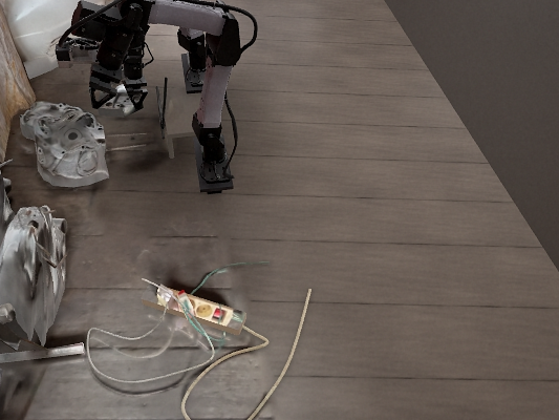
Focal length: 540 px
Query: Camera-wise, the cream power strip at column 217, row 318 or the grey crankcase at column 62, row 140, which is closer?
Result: the cream power strip
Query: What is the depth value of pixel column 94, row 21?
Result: 1.13 m
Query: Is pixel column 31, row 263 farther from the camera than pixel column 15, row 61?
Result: no
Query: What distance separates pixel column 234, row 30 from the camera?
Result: 1.26 m
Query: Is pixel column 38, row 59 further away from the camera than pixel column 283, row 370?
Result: yes
